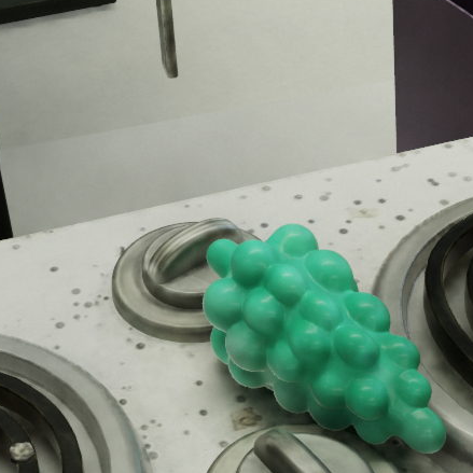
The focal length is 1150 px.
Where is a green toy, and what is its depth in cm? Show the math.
Location: (304, 351)
Endpoints: (273, 391), (379, 299)
Apparent size = √((379 - 273)² + (391 - 299)²) = 140 px
Real size ≈ 3.8 cm
Depth = focal length × real size / apparent size = 1150 × 3.8 / 140 = 31.2 cm
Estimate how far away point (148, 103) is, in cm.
155.1
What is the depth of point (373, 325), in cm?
29.9
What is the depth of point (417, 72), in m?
1.240
